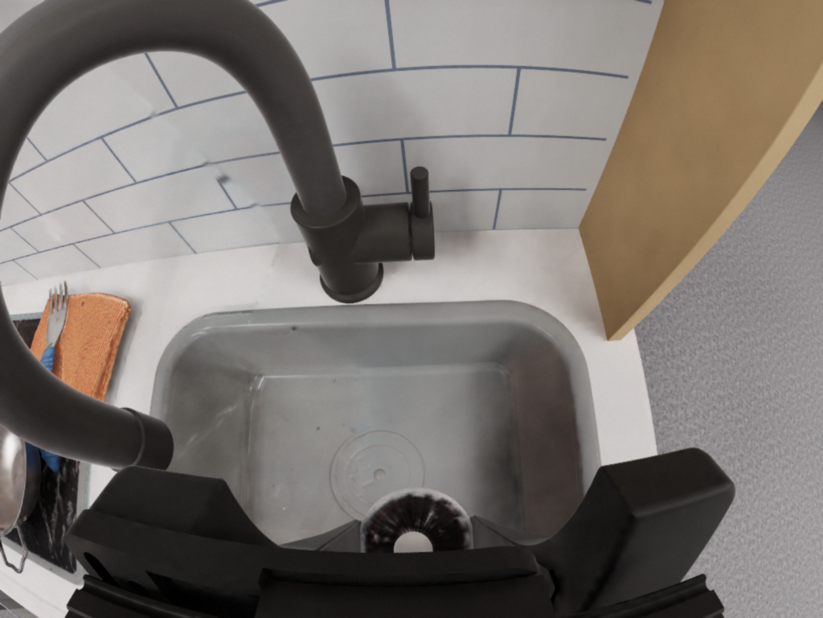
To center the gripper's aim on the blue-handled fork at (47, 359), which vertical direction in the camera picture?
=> up
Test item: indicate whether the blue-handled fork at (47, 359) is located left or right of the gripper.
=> left
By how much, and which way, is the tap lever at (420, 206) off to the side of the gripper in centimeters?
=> right: 0.4
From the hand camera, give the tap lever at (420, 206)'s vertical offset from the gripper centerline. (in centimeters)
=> up: 11.5
